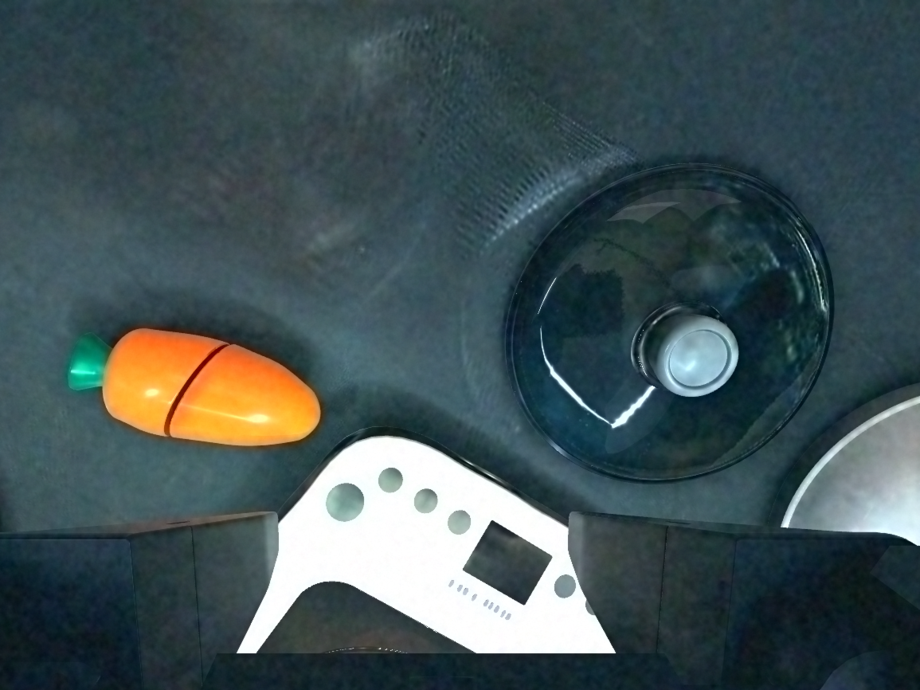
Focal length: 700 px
> find the forward offset of the pot lid located at (732, 292) from the fingertips along the tool axis
[centimetres] Answer in a sentence.
Ignoring sideways offset, the pot lid located at (732, 292) is ahead of the fingertips along the tool axis by 7.0 centimeters.
> Is the spot at pixel (831, 292) beyond where the jaws end up after a 4 centimeters advance along their pointing direction?
Yes.
> how should u move the fingers to reach the spot at pixel (474, 530) (side, height, depth)
[centimetres] Answer in a sentence.
In the end effector's own frame, reaching the spot at pixel (474, 530) takes a move of 1.9 centimeters right, 3.1 centimeters down and 6.7 centimeters forward.
> Which way should you move, and how far in each direction, so you point directly at the pot lid located at (732, 292)? [centimetres] Answer in a sentence.
The gripper is lined up with the pot lid located at (732, 292) once it moves 10.3 centimeters right and 5.2 centimeters up.
